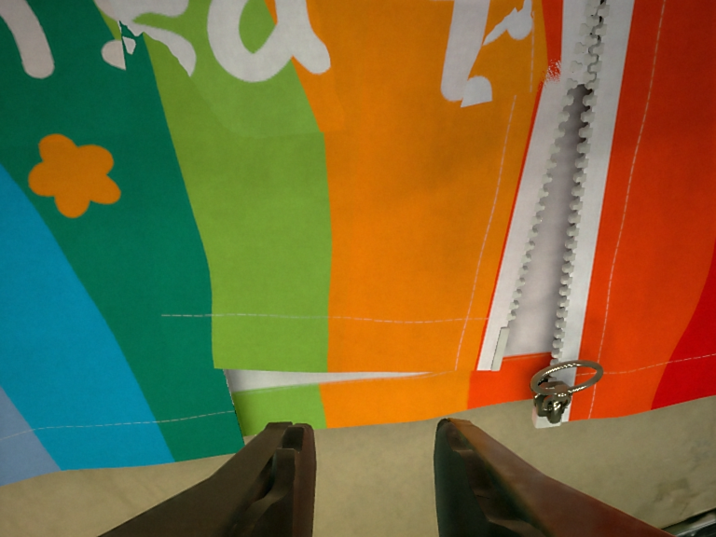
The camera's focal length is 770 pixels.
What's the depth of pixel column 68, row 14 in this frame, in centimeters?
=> Depth: 14.3 cm.
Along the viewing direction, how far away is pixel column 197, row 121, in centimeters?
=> Depth: 16.0 cm.
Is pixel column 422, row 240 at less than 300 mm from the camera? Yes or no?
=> yes
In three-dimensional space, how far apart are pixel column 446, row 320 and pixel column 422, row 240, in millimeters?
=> Roughly 30 mm.
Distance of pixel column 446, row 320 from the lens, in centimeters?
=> Estimated at 20.2 cm.
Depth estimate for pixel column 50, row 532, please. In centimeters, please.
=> Depth: 27.6 cm.
